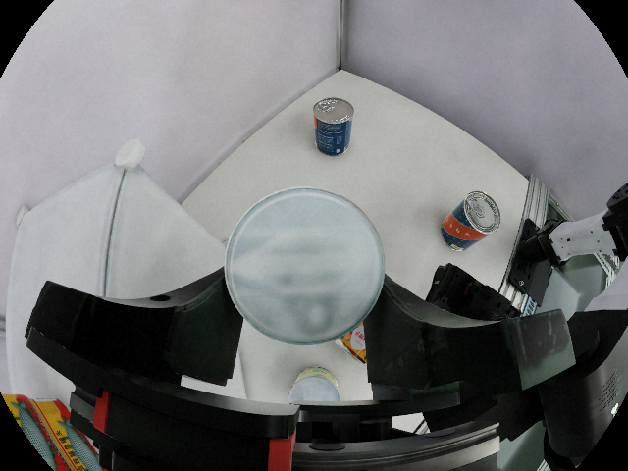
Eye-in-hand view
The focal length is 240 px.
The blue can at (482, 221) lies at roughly 362 mm from the camera.
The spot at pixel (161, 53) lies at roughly 282 mm from the camera.
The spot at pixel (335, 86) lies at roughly 648 mm from the camera.
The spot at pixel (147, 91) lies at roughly 313 mm from the camera.
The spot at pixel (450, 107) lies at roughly 591 mm from the camera.
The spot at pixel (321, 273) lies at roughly 97 mm from the camera.
